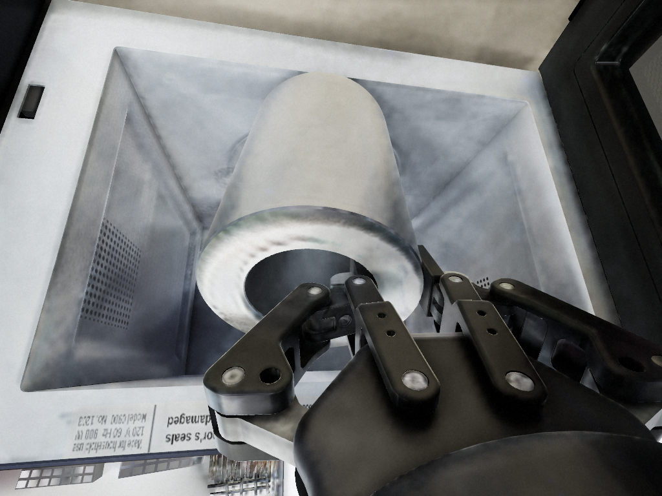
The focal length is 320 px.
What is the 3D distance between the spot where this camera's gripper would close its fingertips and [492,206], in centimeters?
18.0

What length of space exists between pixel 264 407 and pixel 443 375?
0.049 meters

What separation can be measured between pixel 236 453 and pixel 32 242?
149 millimetres

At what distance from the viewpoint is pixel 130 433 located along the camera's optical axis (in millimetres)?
136

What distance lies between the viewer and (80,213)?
0.566 feet

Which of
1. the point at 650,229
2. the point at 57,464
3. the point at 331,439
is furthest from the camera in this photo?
the point at 650,229

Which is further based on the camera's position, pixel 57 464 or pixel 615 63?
pixel 615 63

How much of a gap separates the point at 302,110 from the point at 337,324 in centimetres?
11.7

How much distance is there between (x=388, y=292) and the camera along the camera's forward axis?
0.149 m

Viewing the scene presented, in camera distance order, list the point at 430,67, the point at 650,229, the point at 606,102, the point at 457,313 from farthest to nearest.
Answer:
the point at 430,67 → the point at 606,102 → the point at 650,229 → the point at 457,313

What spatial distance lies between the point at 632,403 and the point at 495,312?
0.128ft

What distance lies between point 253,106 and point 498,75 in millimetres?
202

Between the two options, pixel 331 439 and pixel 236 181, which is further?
pixel 236 181

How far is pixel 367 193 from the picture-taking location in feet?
0.423

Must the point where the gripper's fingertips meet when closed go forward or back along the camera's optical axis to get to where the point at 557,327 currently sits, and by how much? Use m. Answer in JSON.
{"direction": "back", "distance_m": 0.068}

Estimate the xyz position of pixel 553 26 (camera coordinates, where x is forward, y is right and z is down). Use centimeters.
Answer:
(25.8, 18.0, -17.9)

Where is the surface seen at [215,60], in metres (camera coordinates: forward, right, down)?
(0.214, -0.078, -0.126)

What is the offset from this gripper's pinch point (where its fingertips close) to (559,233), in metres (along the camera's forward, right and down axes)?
(0.047, 0.130, -0.018)

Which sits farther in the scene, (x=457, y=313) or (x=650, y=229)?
(x=650, y=229)

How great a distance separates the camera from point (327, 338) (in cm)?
12.7

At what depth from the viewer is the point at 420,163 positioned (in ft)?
1.117

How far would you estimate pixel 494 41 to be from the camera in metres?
0.268

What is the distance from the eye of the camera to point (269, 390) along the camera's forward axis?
8.0 centimetres

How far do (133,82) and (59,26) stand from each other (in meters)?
0.045

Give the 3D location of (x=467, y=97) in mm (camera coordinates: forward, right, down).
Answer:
(250, 107, -119)

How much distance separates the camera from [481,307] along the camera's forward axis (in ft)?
0.344

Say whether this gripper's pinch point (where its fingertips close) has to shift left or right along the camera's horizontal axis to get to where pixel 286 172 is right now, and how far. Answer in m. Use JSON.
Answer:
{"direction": "left", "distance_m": 0.048}
